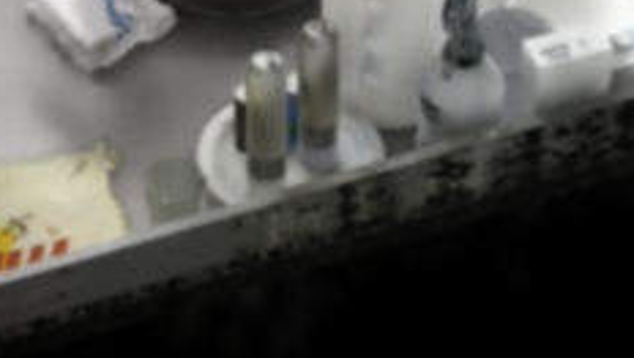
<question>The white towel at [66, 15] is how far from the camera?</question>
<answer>Roughly 447 centimeters.</answer>
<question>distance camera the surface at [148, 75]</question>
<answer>Roughly 445 centimeters.</answer>
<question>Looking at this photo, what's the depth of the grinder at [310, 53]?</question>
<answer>Roughly 419 centimeters.</answer>
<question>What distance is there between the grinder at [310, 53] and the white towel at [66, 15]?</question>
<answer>Roughly 42 centimeters.</answer>
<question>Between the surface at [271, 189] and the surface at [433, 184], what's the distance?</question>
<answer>Roughly 20 centimeters.</answer>
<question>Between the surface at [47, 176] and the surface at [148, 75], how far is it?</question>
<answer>Roughly 22 centimeters.</answer>
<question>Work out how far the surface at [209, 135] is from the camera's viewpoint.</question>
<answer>Roughly 435 centimeters.</answer>
